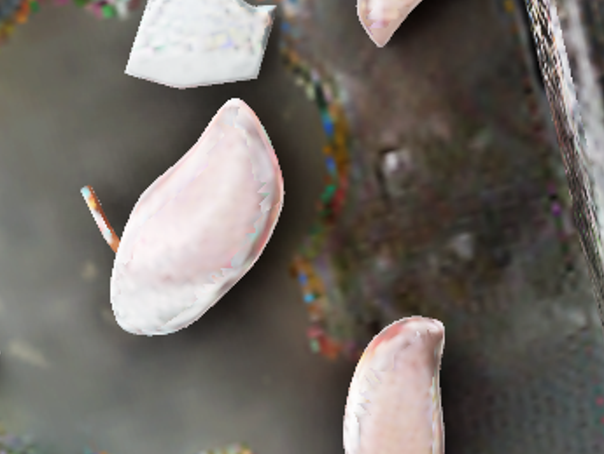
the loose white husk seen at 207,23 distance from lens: 5.0in
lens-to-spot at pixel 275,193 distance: 4.8in
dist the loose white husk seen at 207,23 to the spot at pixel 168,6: 0.2in
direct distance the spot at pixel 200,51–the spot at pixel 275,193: 0.8in
